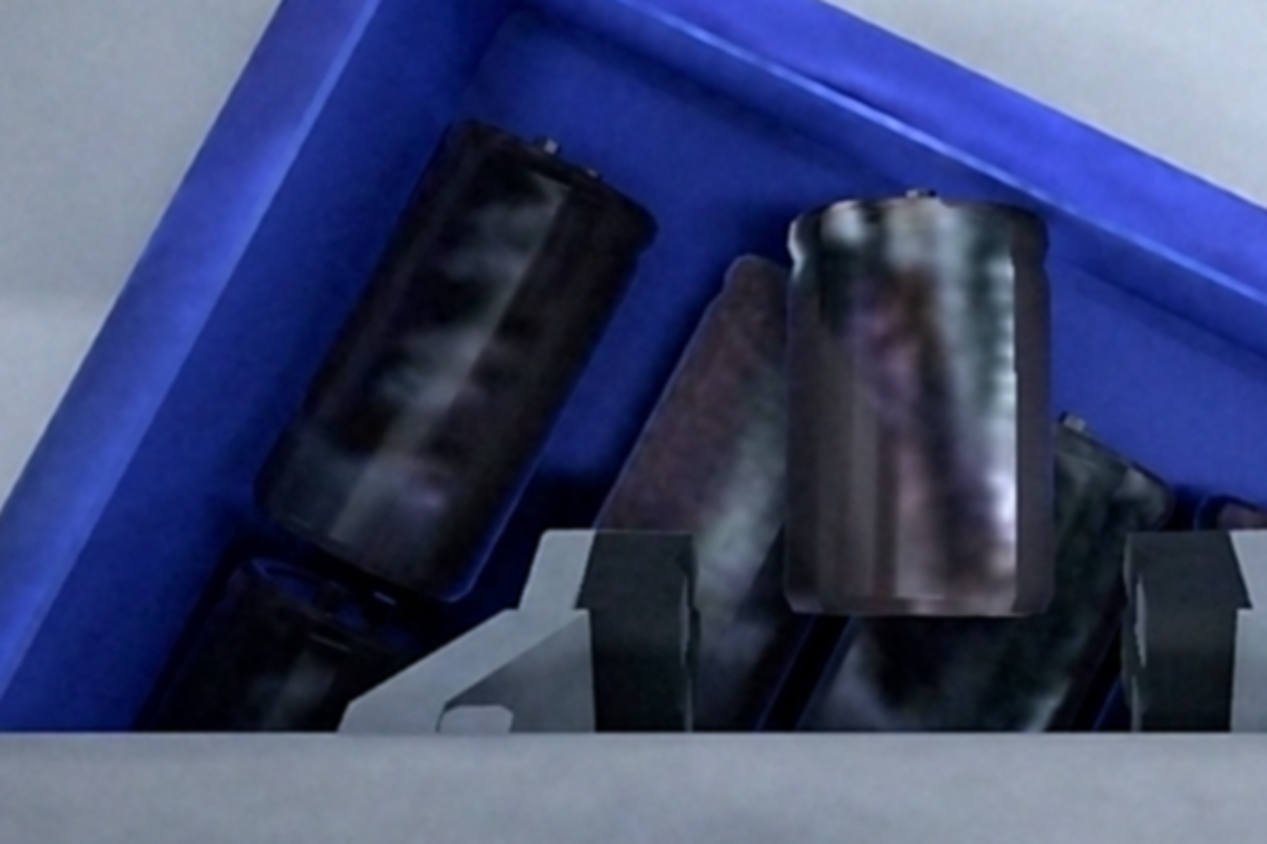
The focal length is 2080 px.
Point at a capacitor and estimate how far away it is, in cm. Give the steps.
Location: (884, 350)
Edges: (918, 189), (918, 615)
Size in pixels = 615 - 189 = 426 px
True size ≈ 4.1 cm
Distance from the camera = focal length * true size / size in pixels = 2080 * 4.1 / 426 = 20.0 cm
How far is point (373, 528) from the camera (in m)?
0.226
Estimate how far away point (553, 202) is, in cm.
23.3
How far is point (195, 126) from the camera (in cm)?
26.5
